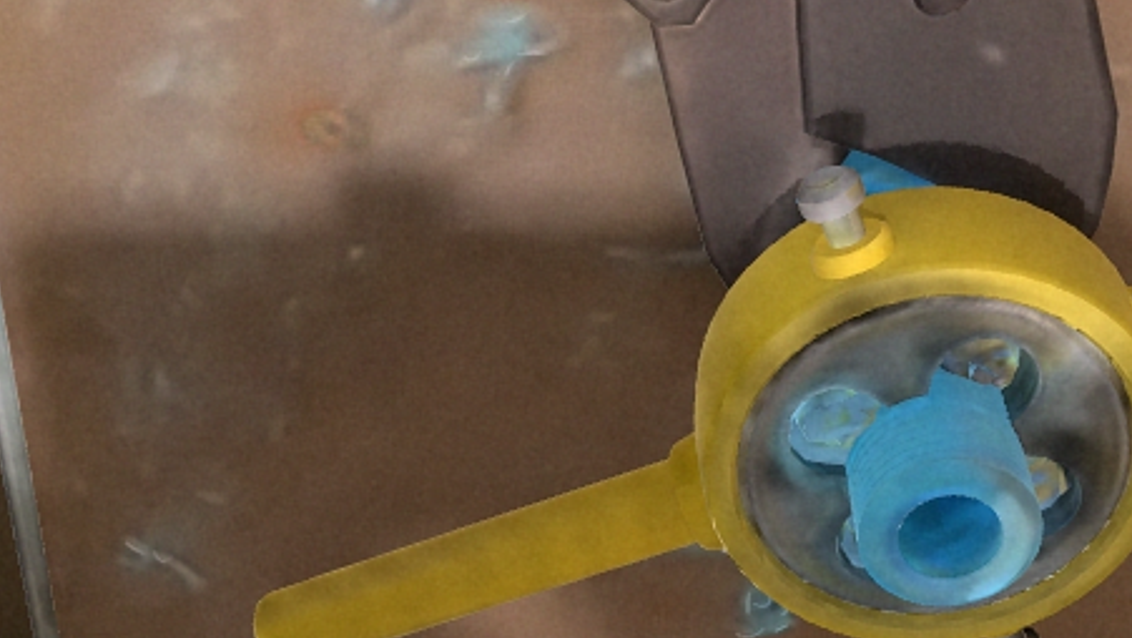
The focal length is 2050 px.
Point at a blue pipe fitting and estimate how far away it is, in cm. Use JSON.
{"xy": [917, 531], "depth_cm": 25.3}
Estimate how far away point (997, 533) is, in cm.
24.4
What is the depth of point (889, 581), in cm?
24.6
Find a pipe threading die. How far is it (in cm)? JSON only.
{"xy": [779, 521], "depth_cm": 26.2}
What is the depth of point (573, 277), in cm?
33.9
